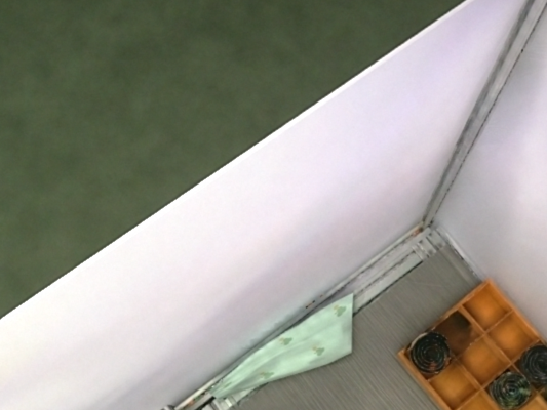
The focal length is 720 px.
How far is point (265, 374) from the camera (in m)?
1.549
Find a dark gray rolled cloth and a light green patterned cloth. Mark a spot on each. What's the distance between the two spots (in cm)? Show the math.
Dark gray rolled cloth: at (534, 365), depth ≈ 154.2 cm
Light green patterned cloth: at (291, 355), depth ≈ 154.5 cm
Offset across the image ≈ 52.2 cm
Depth offset = 154.5 - 154.2 = 0.3 cm
Total distance = √(offset across the image² + depth offset²) = √(52.2² + 0.3²) = 52.2 cm
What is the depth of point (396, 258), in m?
1.672
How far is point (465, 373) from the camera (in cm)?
156.6
